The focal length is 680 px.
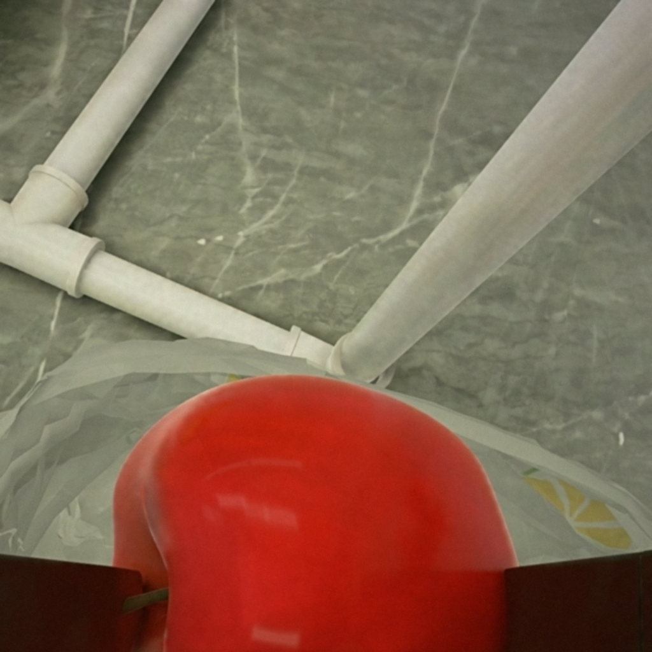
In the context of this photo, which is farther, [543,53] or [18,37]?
[543,53]

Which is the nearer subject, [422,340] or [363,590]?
[363,590]

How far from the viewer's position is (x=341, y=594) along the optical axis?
95mm

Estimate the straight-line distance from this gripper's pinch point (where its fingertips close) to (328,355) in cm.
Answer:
23.7

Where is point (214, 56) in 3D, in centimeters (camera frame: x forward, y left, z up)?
(44.8, 7.4, 17.8)

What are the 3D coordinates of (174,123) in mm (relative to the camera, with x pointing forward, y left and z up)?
(423, 95, 127)

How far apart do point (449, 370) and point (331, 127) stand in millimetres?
179

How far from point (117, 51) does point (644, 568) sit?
444 millimetres

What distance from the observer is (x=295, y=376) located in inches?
5.08

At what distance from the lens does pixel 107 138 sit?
38.0 centimetres

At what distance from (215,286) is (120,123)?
10.8 centimetres

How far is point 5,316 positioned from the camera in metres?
0.356

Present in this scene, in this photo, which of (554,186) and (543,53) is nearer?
(554,186)

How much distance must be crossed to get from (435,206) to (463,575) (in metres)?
0.363

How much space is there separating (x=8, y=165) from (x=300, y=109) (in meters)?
0.183

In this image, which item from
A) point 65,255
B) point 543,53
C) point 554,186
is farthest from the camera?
point 543,53

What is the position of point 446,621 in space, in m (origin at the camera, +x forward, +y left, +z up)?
(0.102, -0.018, -0.045)

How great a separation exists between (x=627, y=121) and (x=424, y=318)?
4.82 inches

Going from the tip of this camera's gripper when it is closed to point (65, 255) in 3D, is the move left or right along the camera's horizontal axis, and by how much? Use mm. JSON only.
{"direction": "left", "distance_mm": 132}

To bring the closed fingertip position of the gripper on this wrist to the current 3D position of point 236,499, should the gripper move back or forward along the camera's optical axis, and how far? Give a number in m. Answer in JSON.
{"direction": "back", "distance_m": 0.025}

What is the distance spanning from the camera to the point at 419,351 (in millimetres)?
405

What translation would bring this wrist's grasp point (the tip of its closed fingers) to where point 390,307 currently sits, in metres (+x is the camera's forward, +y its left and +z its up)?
(0.145, -0.027, 0.057)

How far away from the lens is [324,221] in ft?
1.386

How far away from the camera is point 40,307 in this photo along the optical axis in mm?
362

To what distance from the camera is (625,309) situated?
452 mm

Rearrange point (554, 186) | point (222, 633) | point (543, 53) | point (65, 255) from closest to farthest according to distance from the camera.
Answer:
point (222, 633), point (554, 186), point (65, 255), point (543, 53)

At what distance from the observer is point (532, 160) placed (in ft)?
0.568
